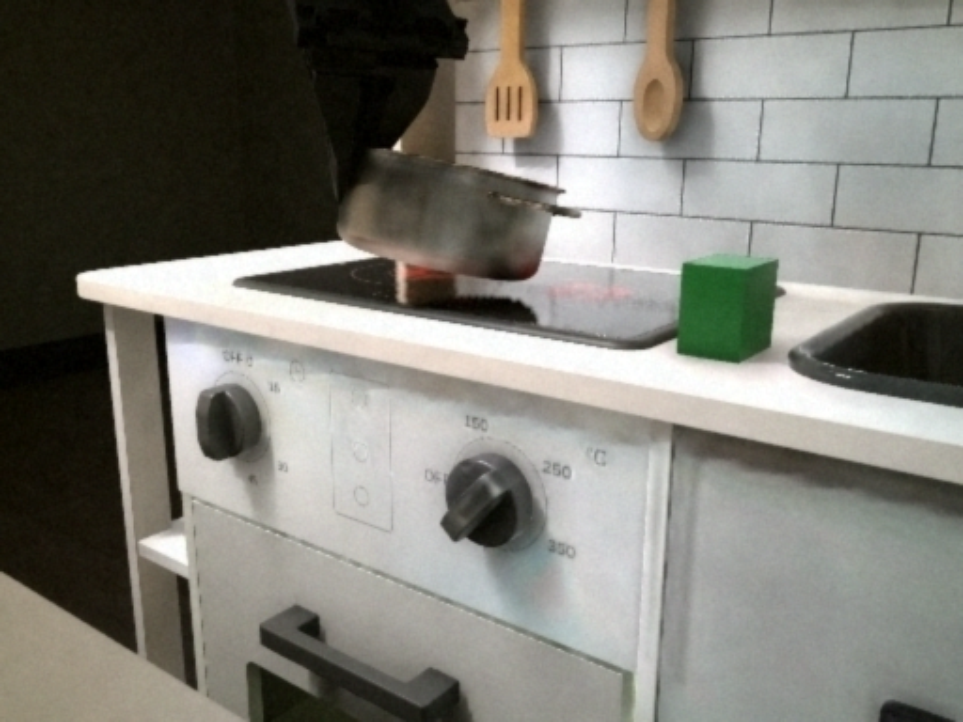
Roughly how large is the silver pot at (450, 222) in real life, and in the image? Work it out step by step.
Real size ≈ 10.6 cm
Edges: (344, 193), (546, 238)
Apparent size = √((546 - 344)² + (238 - 193)²) = 207 px
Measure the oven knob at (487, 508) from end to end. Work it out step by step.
Real size ≈ 4.1 cm
Edges: (482, 545), (495, 453)
Apparent size = √((495 - 482)² + (545 - 453)²) = 93 px
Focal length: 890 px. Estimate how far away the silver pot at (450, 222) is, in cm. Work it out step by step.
Depth = focal length · real size / apparent size = 890 · 10.6 / 207 = 45.6 cm
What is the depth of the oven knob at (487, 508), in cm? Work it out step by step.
Depth = focal length · real size / apparent size = 890 · 4.1 / 93 = 39.2 cm
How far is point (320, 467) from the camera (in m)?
0.463
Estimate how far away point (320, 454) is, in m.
0.461
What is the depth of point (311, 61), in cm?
39.0
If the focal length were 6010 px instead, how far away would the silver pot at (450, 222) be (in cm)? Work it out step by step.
Depth = focal length · real size / apparent size = 6010 · 10.6 / 207 = 307.8 cm
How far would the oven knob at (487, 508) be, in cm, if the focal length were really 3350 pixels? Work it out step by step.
Depth = focal length · real size / apparent size = 3350 · 4.1 / 93 = 147.7 cm
